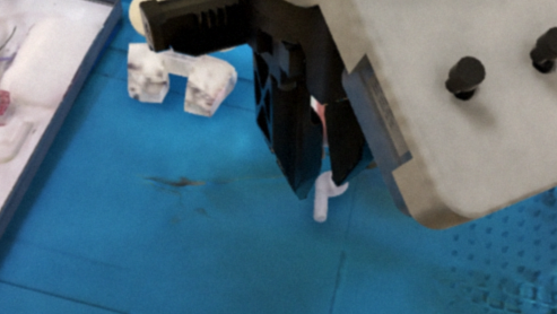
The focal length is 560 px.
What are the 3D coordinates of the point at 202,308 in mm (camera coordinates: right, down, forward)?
(-32, 65, 237)

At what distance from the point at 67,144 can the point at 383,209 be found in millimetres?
157

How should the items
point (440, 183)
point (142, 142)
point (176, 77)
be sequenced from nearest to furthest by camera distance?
point (440, 183)
point (142, 142)
point (176, 77)

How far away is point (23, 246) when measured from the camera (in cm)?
24.5

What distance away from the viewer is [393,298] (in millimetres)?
244

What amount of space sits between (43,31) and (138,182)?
108 millimetres

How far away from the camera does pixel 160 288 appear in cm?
24.0

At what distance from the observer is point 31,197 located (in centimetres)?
25.7

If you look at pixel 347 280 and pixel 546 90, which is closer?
pixel 546 90

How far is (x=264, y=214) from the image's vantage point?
261 millimetres

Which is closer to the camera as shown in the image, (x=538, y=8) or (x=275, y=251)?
(x=538, y=8)

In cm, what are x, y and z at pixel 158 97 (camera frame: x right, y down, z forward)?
(-6.0, -3.0, 28.1)

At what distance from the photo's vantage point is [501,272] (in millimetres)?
258

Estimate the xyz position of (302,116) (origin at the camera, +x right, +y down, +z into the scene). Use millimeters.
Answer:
(8, -13, 177)

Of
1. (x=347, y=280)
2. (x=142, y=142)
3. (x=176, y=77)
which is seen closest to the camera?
(x=347, y=280)

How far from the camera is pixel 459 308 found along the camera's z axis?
248 mm

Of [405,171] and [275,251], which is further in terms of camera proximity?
[275,251]

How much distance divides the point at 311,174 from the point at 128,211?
0.337ft

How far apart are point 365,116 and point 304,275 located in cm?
13.5

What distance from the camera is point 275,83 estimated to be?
0.556 feet

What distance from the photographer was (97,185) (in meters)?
0.26

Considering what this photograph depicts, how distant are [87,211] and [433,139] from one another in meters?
0.19

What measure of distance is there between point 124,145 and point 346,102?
0.13 metres
